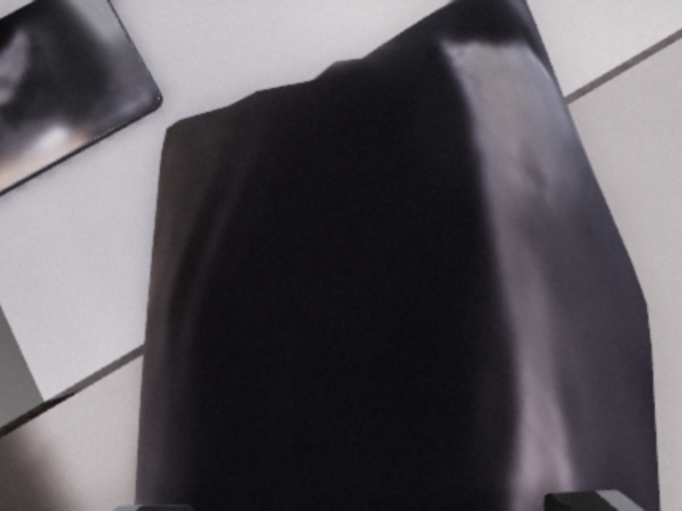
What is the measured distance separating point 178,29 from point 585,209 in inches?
6.24

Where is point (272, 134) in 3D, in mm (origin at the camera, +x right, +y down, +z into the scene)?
(-21, -38, 114)

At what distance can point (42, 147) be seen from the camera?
0.139m

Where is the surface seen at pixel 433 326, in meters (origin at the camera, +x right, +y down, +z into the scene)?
(0.025, 0.019, 0.093)

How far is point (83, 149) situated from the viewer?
139mm

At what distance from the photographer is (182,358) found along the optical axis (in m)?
0.112

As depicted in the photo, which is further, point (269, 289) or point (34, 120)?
point (34, 120)

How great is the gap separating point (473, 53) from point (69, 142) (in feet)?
0.473

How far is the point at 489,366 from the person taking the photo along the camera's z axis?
0.088 m

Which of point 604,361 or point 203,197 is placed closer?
point 604,361

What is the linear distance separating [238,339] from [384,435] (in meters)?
0.048

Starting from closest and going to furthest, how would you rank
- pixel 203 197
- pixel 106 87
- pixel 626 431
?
pixel 626 431 → pixel 203 197 → pixel 106 87

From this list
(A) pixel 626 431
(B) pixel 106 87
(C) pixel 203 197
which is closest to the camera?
(A) pixel 626 431

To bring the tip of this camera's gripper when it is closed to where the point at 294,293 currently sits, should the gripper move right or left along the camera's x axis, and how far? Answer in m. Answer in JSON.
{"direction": "left", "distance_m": 0.019}

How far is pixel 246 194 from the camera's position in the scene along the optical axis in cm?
11.2

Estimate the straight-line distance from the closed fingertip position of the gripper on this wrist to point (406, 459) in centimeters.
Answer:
1.9

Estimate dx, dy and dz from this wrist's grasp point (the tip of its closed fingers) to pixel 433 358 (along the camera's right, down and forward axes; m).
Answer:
(0.018, -0.033, 0.014)

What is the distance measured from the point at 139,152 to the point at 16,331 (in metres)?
0.076

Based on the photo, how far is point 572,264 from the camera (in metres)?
0.090

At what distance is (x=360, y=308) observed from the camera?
99 mm

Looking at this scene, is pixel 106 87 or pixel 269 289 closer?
pixel 269 289

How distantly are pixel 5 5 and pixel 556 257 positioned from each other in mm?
223

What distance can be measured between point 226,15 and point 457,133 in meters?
0.108

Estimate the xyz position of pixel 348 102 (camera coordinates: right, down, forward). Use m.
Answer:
(0.003, -0.047, 0.109)

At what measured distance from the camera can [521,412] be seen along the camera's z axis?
0.085m

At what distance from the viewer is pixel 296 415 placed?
98mm
